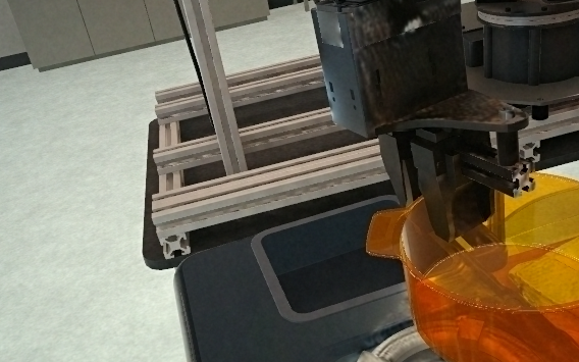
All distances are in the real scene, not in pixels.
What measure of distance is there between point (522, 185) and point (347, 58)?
7.6 cm

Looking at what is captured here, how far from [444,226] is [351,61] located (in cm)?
8.4

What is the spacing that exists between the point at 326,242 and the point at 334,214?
0.85 inches

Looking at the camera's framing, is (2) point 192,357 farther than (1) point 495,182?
Yes

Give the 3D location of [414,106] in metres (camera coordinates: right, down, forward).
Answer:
(0.047, -0.028, 0.223)

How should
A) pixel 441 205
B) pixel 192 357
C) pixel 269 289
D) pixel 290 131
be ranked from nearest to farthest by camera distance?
pixel 441 205 < pixel 192 357 < pixel 269 289 < pixel 290 131

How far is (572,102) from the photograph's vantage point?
1.632 feet

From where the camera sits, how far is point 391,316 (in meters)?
0.313

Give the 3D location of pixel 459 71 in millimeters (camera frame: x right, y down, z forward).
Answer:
(65, -42, 227)

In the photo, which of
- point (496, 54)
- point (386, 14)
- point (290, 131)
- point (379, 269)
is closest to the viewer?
point (386, 14)

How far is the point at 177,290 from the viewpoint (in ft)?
1.231

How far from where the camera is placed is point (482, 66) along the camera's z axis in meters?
0.558

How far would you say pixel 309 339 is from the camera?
12.19 inches

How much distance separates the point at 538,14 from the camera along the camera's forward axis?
0.468m

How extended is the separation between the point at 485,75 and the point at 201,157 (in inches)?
10.76

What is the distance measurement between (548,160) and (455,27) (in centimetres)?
32.7

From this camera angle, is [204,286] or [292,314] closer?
[292,314]

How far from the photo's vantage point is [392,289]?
1.086 ft

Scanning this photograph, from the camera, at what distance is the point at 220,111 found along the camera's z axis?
1.746 feet

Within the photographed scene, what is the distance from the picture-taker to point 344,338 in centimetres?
30.6

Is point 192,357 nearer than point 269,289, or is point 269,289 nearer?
point 192,357

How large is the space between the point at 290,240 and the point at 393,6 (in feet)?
0.768

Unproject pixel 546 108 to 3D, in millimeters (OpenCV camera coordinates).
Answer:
(206, -58, 473)
